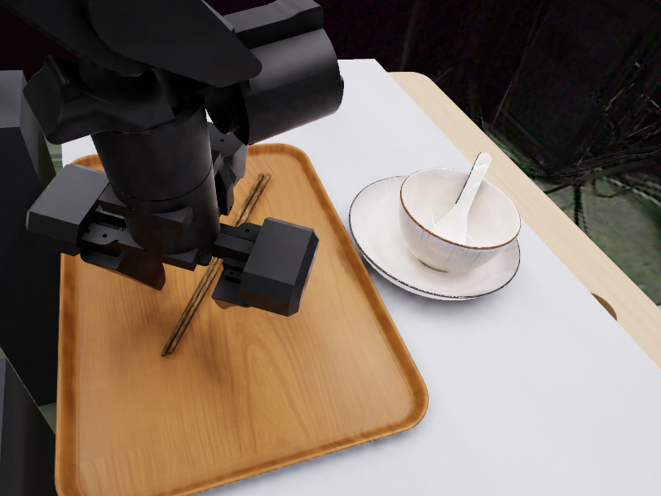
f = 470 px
What distance separates the white ceramic spoon at [448, 230] from the brown wooden chopstick at [179, 334]? Report lengths in cm. Digits only.
=> 28.4
From the viewpoint of this shot, is the brown wooden chopstick at [179, 334] under 77 cm away? Answer yes or no.
=> Yes.
Does the camera see the spot at [454, 263] at a greater distance than the spot at [129, 395]? Answer yes or no.
=> Yes.
Distance from camera to the spot at [591, 437] minus distance to the spot at [271, 104]: what is it? Report lengths in cm. Digits only.
=> 13.5
Of the white ceramic spoon at [448, 230] and the spot at [262, 307], which sits deeper in the scene?
=> white ceramic spoon at [448, 230]
